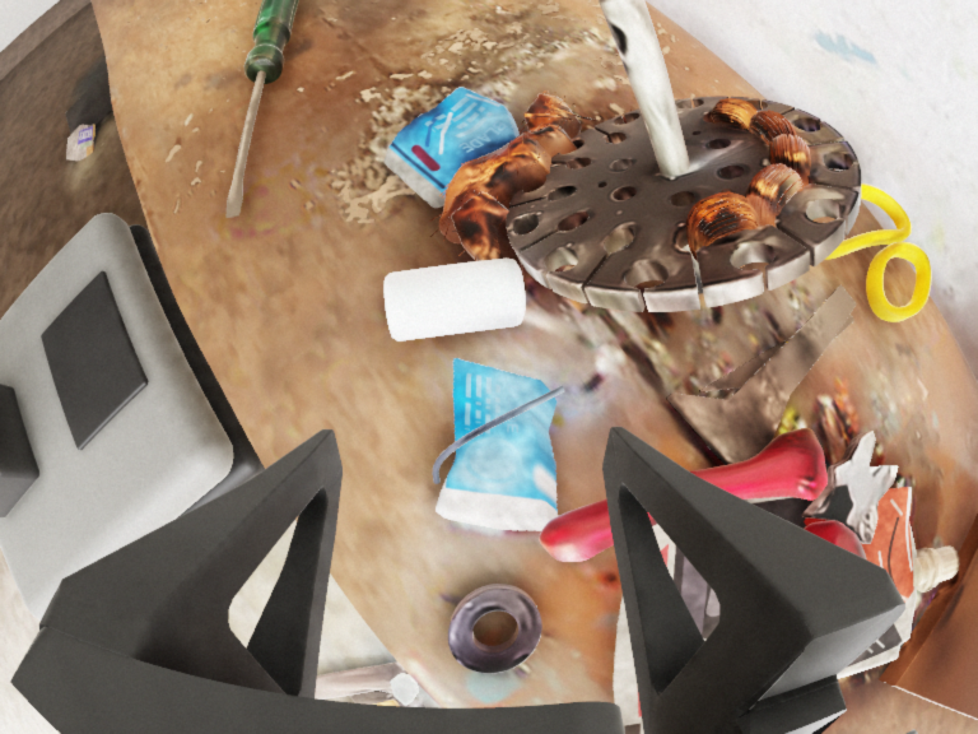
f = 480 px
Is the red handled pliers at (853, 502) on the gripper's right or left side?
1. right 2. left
1

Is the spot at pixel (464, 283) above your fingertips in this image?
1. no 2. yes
2

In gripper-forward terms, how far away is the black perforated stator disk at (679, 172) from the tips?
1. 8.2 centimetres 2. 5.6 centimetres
1

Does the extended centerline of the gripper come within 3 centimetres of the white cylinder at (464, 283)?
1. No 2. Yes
2

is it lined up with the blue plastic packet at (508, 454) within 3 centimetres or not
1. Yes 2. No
2

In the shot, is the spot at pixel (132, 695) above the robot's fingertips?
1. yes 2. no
2

